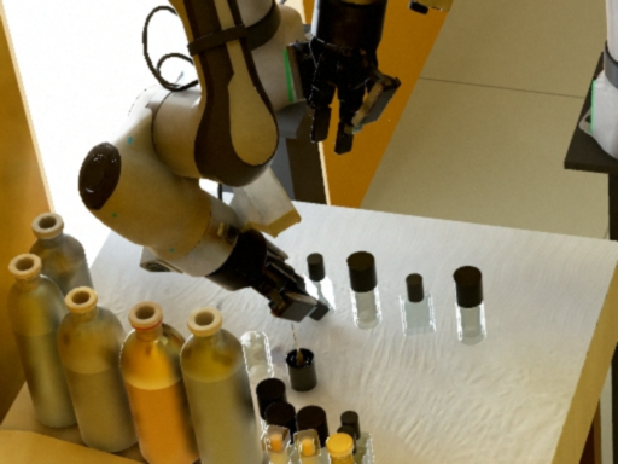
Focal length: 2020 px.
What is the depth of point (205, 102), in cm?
205.6
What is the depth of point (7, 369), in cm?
242.0
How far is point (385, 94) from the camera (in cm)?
209.6
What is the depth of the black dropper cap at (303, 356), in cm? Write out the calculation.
Physical span ≈ 3.1 cm
Edges: (286, 359), (313, 355)
Span in the image = √((313 - 286)² + (359 - 355)²) = 27 px
Distance = focal length · physical span / span in the image = 2020 · 3.1 / 27 = 231.9 cm
